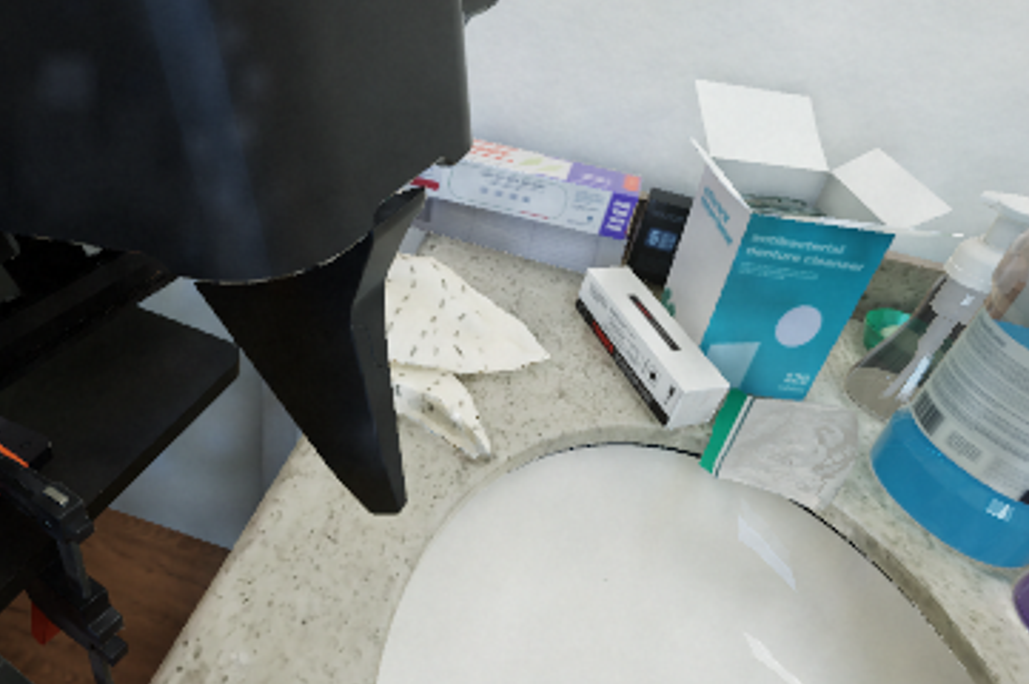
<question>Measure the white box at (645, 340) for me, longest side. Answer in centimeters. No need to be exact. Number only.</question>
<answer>16</answer>
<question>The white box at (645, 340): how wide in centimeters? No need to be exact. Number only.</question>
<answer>6</answer>
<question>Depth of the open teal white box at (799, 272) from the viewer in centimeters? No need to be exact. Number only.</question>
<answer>51</answer>
